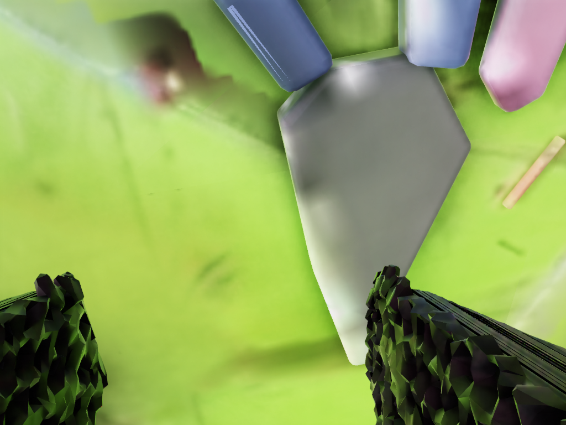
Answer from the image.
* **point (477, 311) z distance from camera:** 8.0 inches
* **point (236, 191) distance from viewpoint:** 7.0 inches
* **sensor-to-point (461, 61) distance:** 5.8 inches
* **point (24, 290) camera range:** 7.4 inches
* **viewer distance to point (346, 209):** 6.5 inches
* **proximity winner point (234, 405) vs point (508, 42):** Point (508, 42)
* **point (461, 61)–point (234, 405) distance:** 5.4 inches
